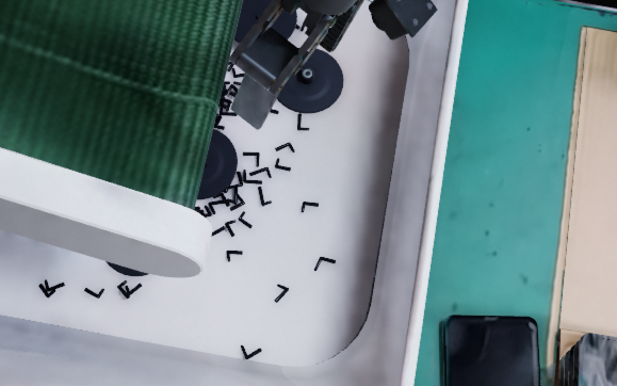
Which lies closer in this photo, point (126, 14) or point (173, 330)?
point (126, 14)

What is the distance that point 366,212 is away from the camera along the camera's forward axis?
102.1cm

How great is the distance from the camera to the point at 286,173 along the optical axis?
1.03m

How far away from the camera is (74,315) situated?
979 millimetres

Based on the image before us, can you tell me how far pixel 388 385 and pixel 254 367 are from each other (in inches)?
5.15

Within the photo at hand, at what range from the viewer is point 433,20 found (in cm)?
104.4

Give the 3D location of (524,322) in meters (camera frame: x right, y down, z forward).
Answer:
(0.175, 0.105, 0.985)

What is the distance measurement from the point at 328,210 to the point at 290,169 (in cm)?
4.8

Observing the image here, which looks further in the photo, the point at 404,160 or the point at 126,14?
the point at 404,160

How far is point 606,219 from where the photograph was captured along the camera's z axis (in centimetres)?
102.8

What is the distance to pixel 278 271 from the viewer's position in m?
1.00

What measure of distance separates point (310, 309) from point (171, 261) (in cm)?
21.7

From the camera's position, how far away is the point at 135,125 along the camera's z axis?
2.647 feet

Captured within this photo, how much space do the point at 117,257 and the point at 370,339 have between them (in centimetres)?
24.9

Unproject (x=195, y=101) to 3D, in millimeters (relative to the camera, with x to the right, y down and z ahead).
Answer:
(-77, -62, 829)

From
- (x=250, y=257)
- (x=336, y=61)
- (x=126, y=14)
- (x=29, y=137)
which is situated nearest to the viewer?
(x=29, y=137)

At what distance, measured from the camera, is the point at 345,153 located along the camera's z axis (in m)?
1.04

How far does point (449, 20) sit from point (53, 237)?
0.37m

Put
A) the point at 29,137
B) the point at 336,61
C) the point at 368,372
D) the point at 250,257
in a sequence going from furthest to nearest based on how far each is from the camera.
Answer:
the point at 336,61 → the point at 250,257 → the point at 368,372 → the point at 29,137

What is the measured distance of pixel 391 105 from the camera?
1059mm

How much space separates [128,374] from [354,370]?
6.84 inches

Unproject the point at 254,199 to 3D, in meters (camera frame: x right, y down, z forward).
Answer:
(-0.045, 0.006, 1.022)
